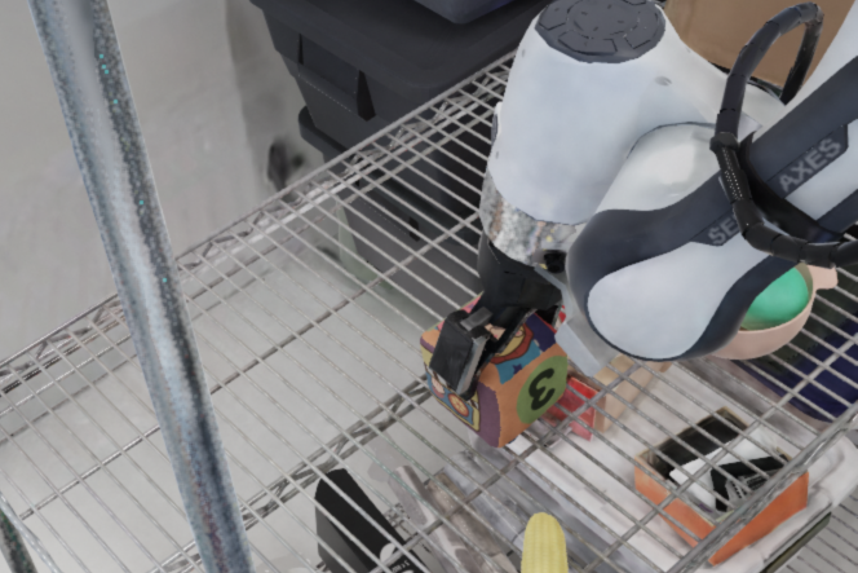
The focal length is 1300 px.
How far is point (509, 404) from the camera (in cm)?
97.5
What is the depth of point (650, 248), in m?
0.67
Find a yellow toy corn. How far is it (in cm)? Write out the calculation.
Pixel: (539, 549)
Edges: (522, 559), (567, 559)
Apparent span = 567 − 522 = 45 px
True span ≈ 3.1 cm
Distance from the camera = focal length × true span ÷ apparent span = 1300 × 3.1 ÷ 45 = 89.6 cm
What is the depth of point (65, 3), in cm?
36.5
